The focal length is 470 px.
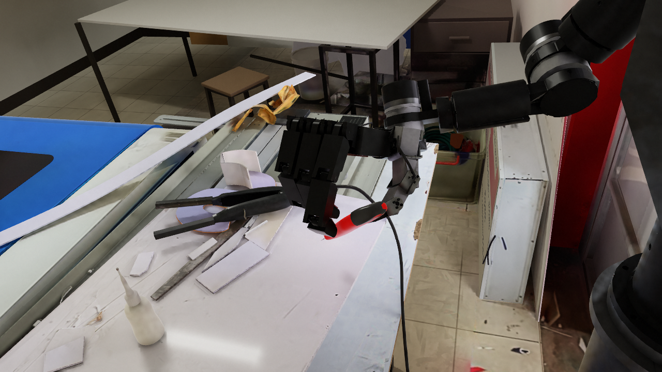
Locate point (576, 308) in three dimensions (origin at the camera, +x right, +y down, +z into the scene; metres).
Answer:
(0.993, 0.494, 1.903)

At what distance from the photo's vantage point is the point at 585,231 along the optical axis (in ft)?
6.734

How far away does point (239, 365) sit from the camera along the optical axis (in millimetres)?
617

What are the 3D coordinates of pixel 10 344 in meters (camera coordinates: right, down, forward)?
(-0.463, 0.229, 0.679)

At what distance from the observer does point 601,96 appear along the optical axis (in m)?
1.732

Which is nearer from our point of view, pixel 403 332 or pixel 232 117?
pixel 403 332

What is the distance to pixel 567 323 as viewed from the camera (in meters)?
1.849

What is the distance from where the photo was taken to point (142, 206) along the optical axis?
0.900 m

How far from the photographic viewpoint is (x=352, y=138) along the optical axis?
60.9cm

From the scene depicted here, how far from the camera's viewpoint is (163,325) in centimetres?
67.7

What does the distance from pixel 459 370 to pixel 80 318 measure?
1.415 m

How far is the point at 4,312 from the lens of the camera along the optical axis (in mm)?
812

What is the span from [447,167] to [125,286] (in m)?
1.976

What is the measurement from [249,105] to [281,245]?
497 mm

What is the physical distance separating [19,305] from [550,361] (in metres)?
1.680

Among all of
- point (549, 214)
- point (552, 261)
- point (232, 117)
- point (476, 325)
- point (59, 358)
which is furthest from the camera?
point (552, 261)
